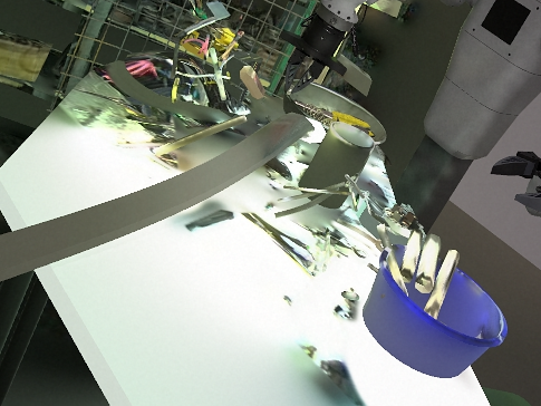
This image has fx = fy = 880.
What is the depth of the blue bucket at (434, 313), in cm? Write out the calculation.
Actual size ≈ 20.7 cm
Edge pixels: (382, 250), (469, 366)
Size in pixels = √((469 − 382)² + (366 − 250)²) = 145 px
Distance from the camera = focal length × actual size ÷ size in pixels = 880 × 20.7 ÷ 145 = 125.6 cm
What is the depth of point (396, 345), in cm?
125.5
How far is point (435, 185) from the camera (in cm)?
204.8
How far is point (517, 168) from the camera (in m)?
1.469
